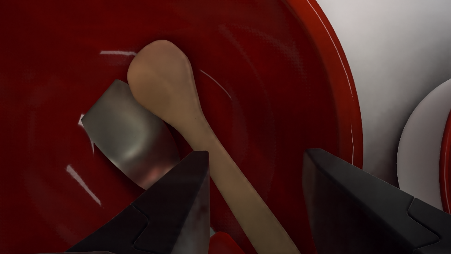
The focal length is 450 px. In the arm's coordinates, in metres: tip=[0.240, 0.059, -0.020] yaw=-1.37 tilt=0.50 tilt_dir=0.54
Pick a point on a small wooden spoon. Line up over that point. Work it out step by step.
Small wooden spoon: pixel (164, 85)
Where the gripper would land: (271, 162)
Gap right in the image ~ -0.041 m
Gap up in the image ~ 0.032 m
Image right, in the arm's axes = (cos(yaw), sin(yaw)) = (cos(-1.37), sin(-1.37)) = (0.199, -0.980)
Image up, in the arm's axes = (-sin(yaw), cos(yaw)) = (0.980, 0.199)
Move = gap right * image right + gap up * image up = -0.041 * (0.199, -0.980) + 0.032 * (0.980, 0.199) = (0.023, 0.047) m
New position = tip + move = (0.240, 0.059) + (0.023, 0.047) = (0.263, 0.106) m
Length of the move = sqrt(0.023**2 + 0.047**2) = 0.052 m
Lined up before the move (within 0.02 m)? 0.052 >= 0.02, so no
